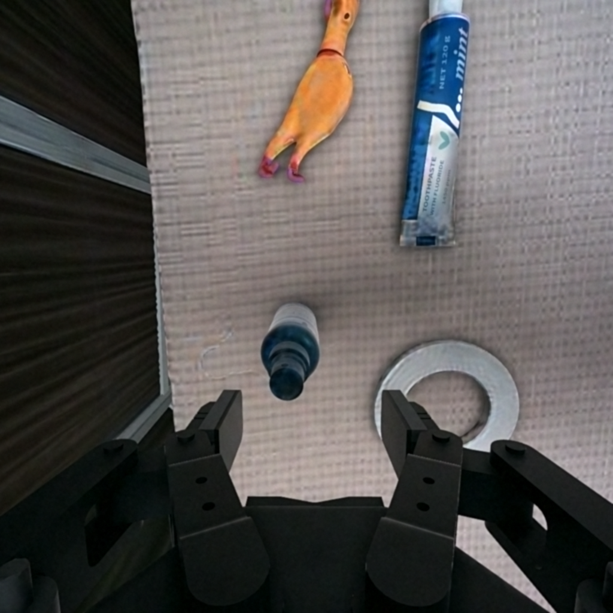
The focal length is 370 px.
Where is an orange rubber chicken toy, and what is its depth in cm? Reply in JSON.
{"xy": [321, 79], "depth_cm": 27.4}
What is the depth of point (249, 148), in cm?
31.6
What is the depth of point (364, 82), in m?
0.307
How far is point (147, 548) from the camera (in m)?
0.626
